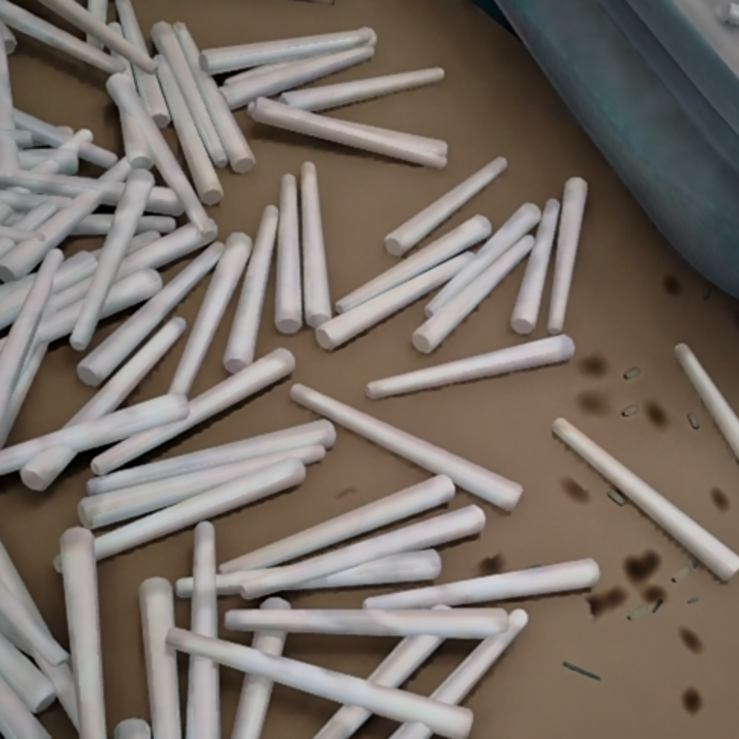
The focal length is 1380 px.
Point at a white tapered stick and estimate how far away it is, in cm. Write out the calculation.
Position in the image: (365, 426)
Edge pixels: (292, 387), (518, 500)
Apparent size = √((518 - 292)² + (500 - 387)²) = 253 px
Real size ≈ 5.3 cm
Distance = focal length · real size / apparent size = 1380 · 5.3 / 253 = 28.9 cm
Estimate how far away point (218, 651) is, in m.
0.24
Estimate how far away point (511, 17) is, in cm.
39.7
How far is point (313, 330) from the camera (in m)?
0.30
